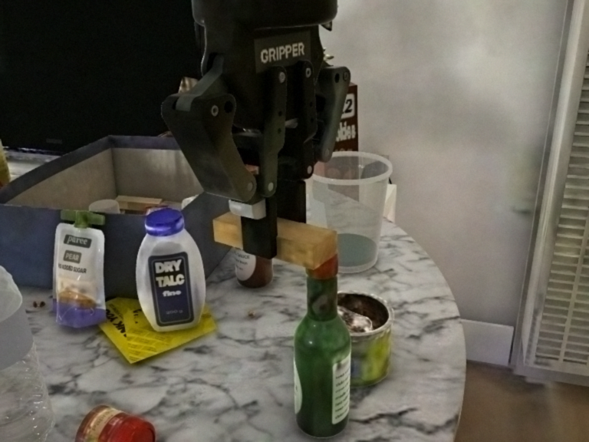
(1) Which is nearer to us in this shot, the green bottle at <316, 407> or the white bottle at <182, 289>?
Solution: the green bottle
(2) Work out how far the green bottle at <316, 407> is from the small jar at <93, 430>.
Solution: 18.3 cm
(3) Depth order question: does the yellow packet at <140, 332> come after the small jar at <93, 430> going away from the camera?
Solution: yes
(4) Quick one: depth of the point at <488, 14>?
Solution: 134.4 cm
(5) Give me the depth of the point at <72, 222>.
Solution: 67.6 cm
